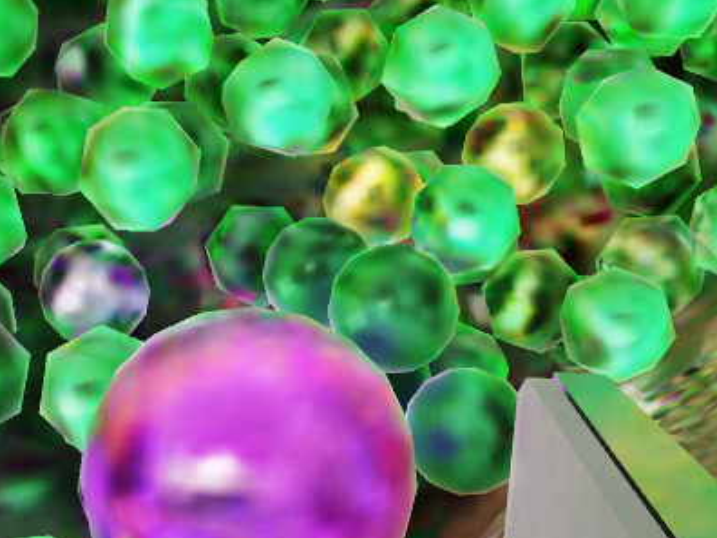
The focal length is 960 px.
What's the depth to the point at column 422, row 432?
A) 4 inches B) 2 inches C) 3 inches D) 1 inch
A
Quick one: is the point at column 422, row 432 leftward of the tool tip?
A) Yes B) No
B
